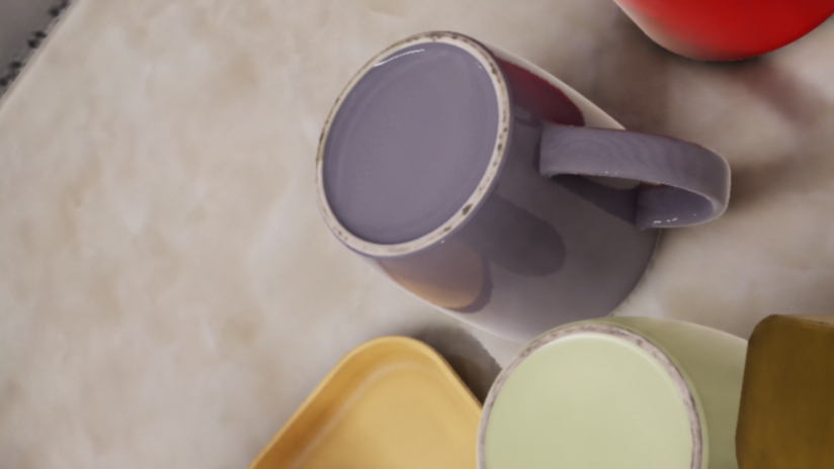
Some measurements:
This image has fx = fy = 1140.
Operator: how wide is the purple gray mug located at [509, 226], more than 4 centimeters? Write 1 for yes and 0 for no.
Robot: 1
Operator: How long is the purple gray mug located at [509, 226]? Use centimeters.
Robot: 11.5
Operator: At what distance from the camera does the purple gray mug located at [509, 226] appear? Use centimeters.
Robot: 33.0
